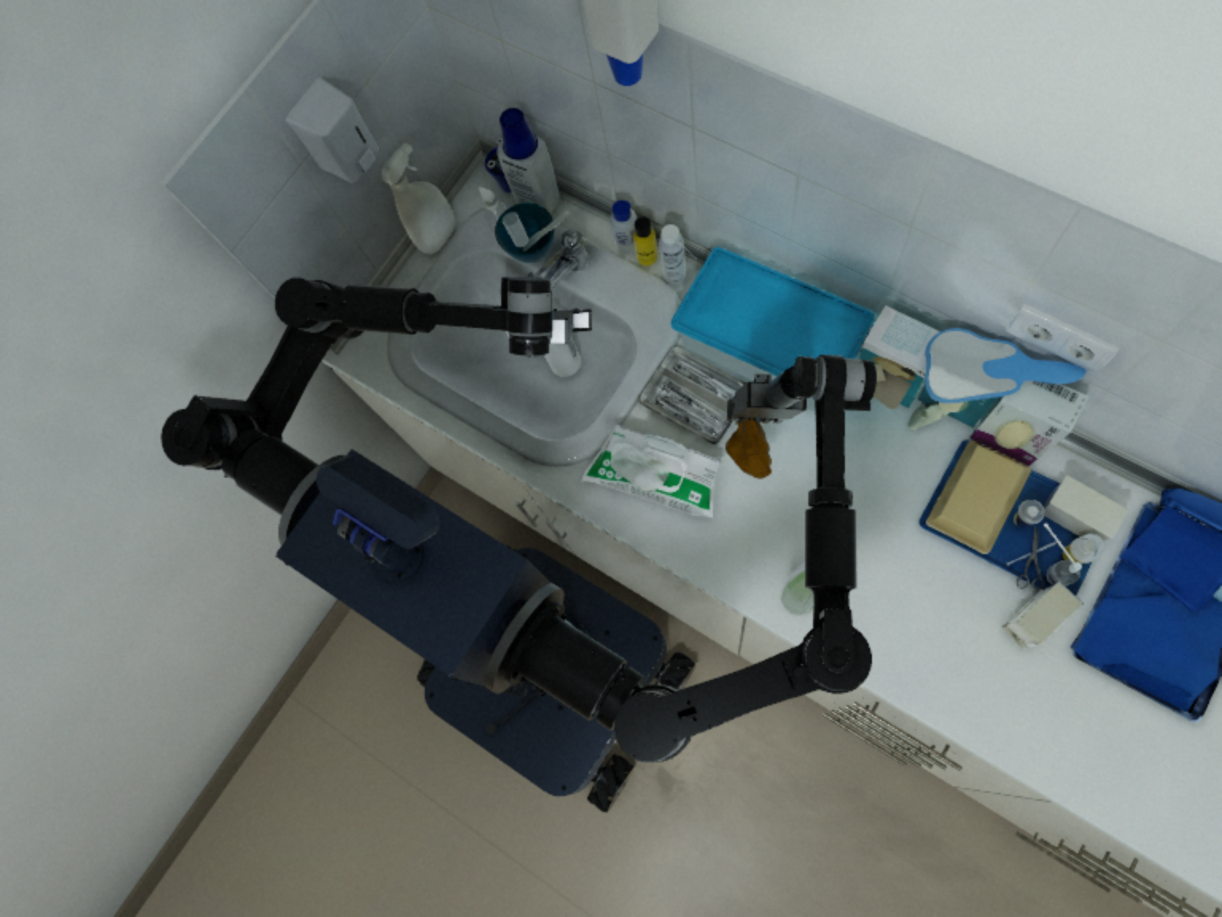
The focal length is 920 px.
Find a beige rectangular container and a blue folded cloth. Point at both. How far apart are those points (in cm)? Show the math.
Beige rectangular container: at (987, 473), depth ≈ 166.3 cm
Blue folded cloth: at (1179, 569), depth ≈ 161.1 cm
Offset across the image ≈ 35.7 cm
Depth offset = 166.3 - 161.1 = 5.2 cm
Straight-line distance = √(offset across the image² + depth offset²) = √(35.7² + 5.2²) = 36.1 cm
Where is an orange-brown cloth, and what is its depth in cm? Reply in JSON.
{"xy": [739, 444], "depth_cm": 160.2}
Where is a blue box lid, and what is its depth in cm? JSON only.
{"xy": [748, 298], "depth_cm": 175.8}
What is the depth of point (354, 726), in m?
2.624
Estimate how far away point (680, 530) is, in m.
1.767
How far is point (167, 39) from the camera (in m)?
1.290
